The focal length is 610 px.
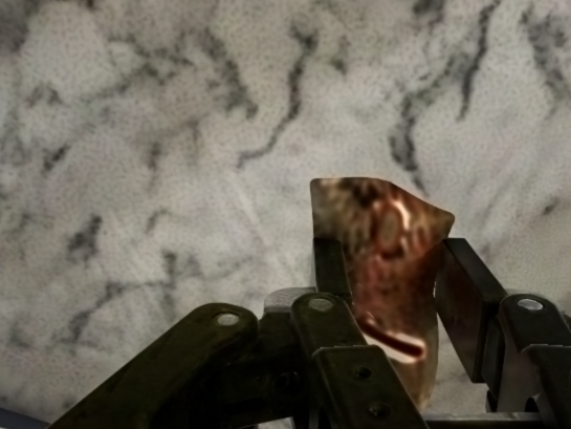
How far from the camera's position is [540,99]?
1.035 feet

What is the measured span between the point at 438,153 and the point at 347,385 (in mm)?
252

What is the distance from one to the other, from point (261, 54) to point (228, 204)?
0.268 ft

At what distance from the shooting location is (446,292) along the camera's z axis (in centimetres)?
15.8

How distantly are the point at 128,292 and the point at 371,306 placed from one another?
0.214m

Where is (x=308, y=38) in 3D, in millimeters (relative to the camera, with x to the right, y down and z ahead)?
(12, -88, 304)

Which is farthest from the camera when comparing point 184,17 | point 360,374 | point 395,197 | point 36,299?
point 36,299

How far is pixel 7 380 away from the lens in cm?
36.6

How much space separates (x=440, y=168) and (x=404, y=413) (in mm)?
257

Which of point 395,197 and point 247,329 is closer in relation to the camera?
point 247,329

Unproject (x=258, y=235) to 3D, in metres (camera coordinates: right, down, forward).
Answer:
(-0.015, 0.011, 0.339)

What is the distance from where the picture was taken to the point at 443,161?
0.326 meters

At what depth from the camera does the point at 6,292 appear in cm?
34.8

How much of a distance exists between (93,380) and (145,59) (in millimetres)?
190

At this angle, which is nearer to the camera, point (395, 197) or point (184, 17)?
point (395, 197)

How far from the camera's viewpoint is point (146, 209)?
1.091 feet

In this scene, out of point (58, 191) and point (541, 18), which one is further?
point (58, 191)

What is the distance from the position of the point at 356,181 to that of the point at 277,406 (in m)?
0.062

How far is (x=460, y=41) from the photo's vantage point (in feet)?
1.001

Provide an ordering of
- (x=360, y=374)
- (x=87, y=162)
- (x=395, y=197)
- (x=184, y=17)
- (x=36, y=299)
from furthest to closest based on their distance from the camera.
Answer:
(x=36, y=299), (x=87, y=162), (x=184, y=17), (x=395, y=197), (x=360, y=374)

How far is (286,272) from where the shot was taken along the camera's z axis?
1.136 ft

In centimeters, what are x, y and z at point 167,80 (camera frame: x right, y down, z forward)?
(-6.0, -6.8, 31.0)

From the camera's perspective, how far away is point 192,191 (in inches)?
12.98
